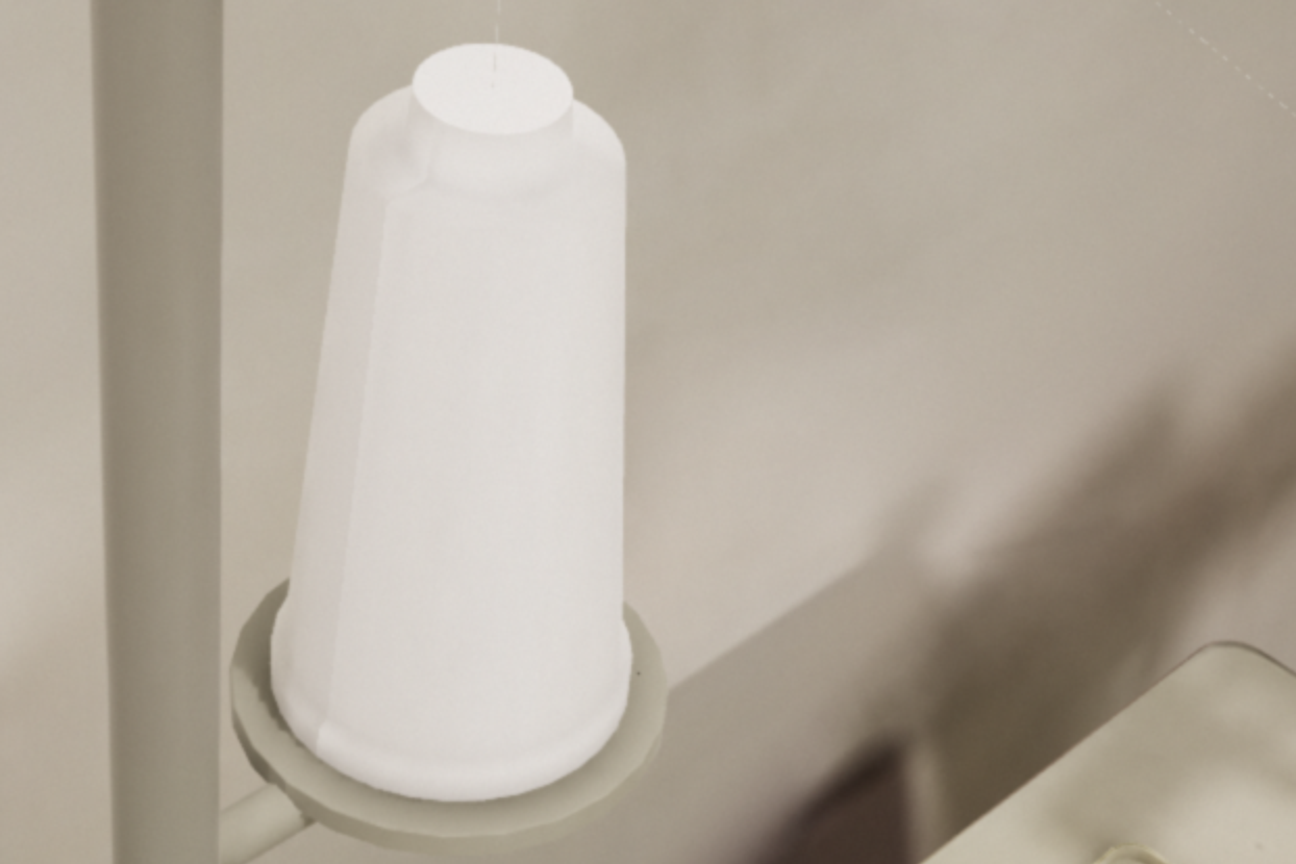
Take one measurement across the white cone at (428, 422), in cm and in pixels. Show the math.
True size ≈ 4.9 cm
Opposite edges: (312, 422), (622, 422)
Apparent size = 622 − 312 = 310 px
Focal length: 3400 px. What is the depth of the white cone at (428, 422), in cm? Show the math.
Distance = focal length × true size / apparent size = 3400 × 4.9 / 310 = 53.7 cm
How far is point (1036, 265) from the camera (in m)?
1.160
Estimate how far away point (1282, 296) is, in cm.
134.1
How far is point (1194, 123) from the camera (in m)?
1.197
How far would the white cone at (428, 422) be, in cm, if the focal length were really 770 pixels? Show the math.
Distance = focal length × true size / apparent size = 770 × 4.9 / 310 = 12.2 cm
